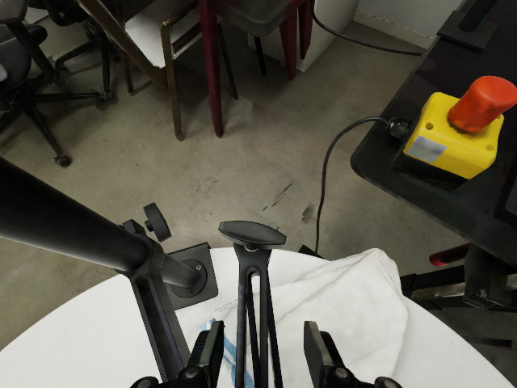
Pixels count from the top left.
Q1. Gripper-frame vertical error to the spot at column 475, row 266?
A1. 1.5 centimeters down

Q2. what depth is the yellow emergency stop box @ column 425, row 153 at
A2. 26.1 centimeters

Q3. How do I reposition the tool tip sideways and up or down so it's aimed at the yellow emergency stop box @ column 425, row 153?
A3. 17.8 centimeters right and 12.3 centimeters up

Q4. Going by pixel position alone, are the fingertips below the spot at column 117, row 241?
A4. yes

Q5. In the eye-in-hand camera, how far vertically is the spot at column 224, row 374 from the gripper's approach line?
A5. 13.5 centimeters down

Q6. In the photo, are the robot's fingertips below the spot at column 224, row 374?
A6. no

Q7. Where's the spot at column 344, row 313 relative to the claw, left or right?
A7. right

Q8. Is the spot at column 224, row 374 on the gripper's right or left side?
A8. left

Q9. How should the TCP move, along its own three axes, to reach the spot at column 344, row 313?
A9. 10.7 centimeters right, 7.7 centimeters down and 14.8 centimeters forward

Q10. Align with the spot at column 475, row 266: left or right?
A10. right

